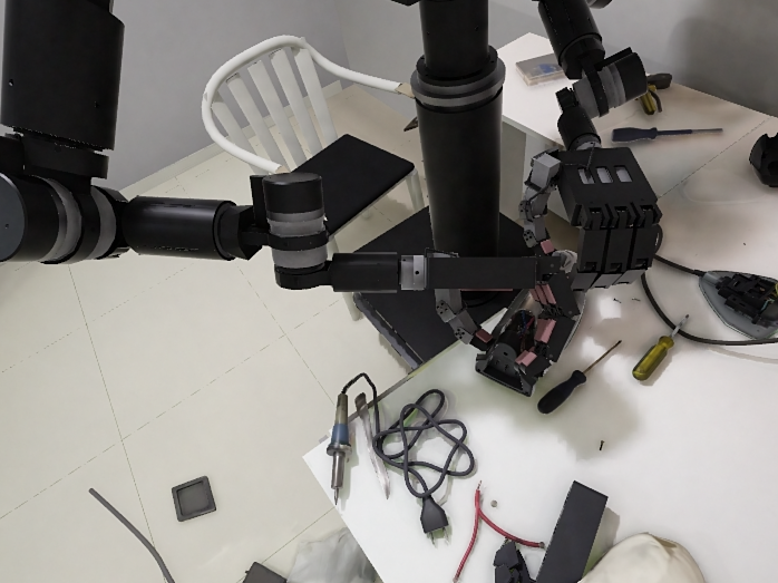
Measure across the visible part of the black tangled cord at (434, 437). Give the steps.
Actual size ≈ 12.6 cm
Edge pixels: (391, 464), (461, 421)
Size in pixels = √((461 - 391)² + (464 - 421)²) = 82 px
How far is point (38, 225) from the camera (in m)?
0.474
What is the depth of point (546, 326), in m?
0.561
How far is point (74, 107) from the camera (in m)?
0.485
